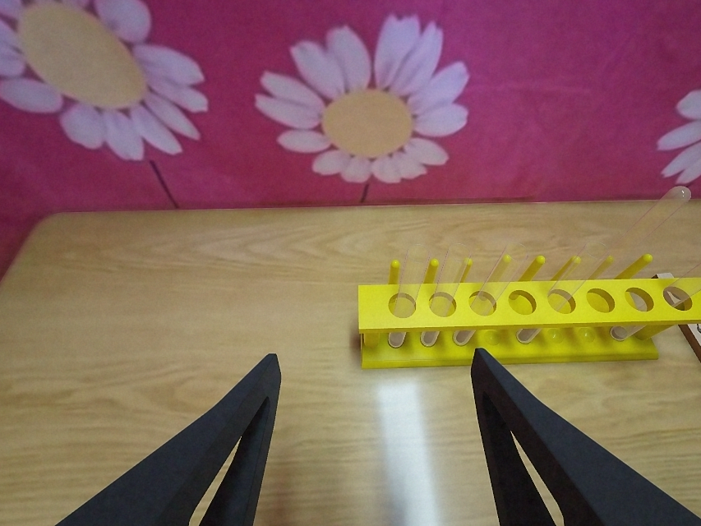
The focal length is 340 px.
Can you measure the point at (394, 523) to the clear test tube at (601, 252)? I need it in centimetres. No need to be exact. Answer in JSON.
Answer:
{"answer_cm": 25}
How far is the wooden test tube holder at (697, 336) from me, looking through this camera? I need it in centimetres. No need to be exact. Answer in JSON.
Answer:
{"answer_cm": 32}
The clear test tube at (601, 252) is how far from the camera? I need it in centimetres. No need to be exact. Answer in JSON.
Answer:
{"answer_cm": 22}
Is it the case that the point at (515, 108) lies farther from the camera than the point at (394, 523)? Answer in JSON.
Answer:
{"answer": true}
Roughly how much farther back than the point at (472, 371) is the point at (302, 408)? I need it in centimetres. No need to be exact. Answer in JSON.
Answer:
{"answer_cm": 19}
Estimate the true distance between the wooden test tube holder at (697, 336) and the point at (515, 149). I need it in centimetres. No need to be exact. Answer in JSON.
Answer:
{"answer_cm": 26}
